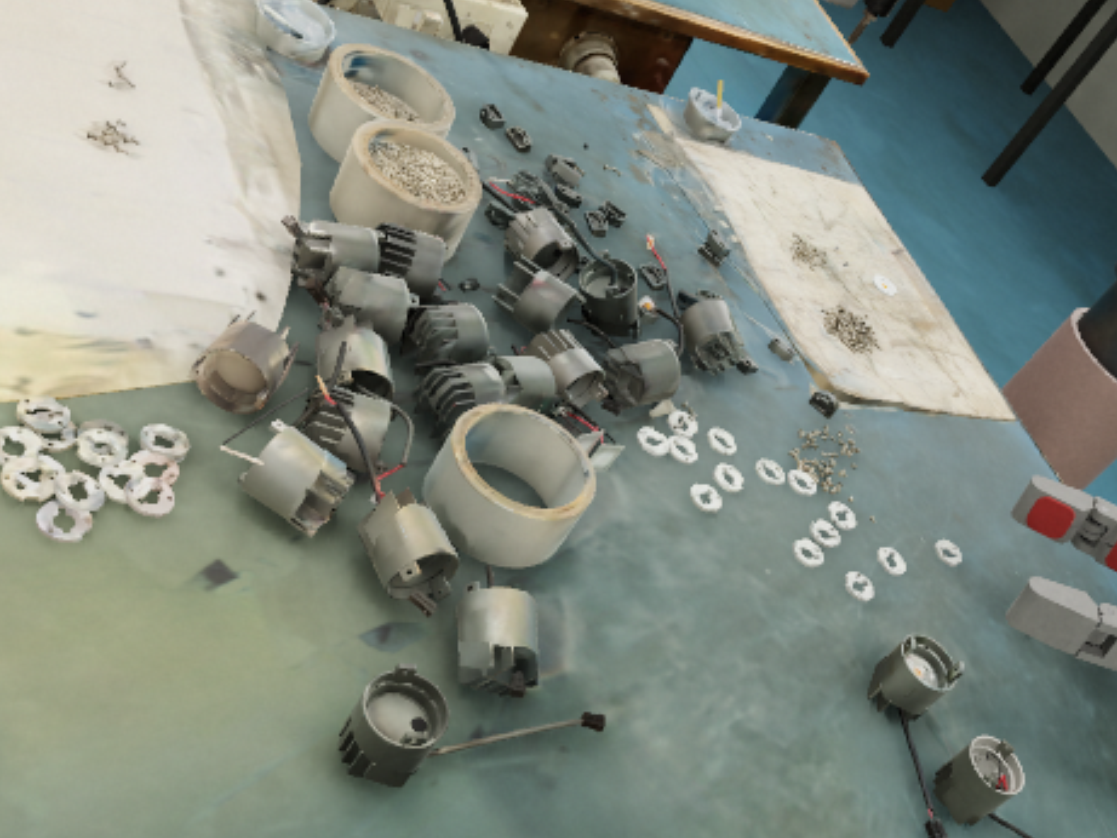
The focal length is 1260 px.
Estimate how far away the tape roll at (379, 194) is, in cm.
84.6
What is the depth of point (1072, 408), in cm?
142.2
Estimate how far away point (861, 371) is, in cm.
111.9
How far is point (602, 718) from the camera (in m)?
0.70
